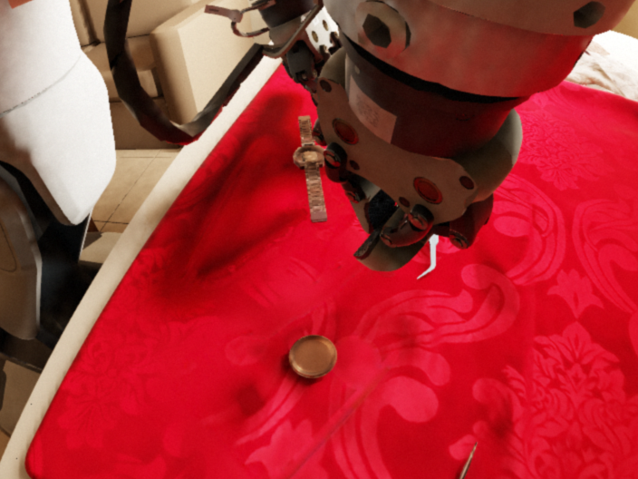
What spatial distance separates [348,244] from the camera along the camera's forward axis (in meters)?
0.37

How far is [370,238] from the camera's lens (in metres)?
0.22

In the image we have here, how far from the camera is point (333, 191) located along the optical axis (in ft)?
1.37

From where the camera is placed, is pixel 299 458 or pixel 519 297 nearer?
pixel 299 458

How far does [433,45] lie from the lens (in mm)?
78

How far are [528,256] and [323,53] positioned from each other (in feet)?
0.88

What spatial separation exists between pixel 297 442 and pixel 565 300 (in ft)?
0.80

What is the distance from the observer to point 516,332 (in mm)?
291

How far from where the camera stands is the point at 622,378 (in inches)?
10.00

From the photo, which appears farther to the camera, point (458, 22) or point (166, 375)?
point (166, 375)

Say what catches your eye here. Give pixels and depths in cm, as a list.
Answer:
- silver wristwatch (319,210): 39.5 cm

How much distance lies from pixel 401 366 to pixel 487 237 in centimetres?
15.7

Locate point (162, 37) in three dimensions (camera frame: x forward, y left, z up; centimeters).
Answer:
(150.2, 62.9, 82.9)

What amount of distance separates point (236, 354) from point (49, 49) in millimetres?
374

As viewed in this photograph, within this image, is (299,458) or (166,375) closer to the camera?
(299,458)

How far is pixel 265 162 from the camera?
0.46 m

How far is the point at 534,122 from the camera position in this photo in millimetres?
511

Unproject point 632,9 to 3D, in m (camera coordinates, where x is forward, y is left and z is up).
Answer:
(1.206, -1.273, 0.957)
